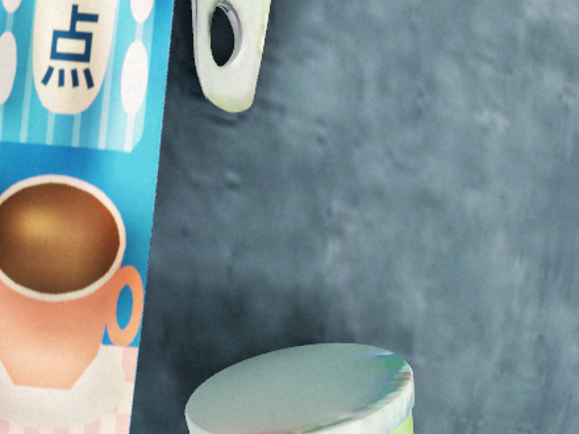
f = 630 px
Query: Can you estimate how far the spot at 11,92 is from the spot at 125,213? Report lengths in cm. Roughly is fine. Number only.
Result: 4
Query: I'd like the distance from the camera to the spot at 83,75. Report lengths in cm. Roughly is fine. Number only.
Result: 16
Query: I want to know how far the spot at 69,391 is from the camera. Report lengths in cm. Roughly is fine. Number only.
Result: 16
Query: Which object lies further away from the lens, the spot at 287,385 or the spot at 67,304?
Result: spot at 287,385
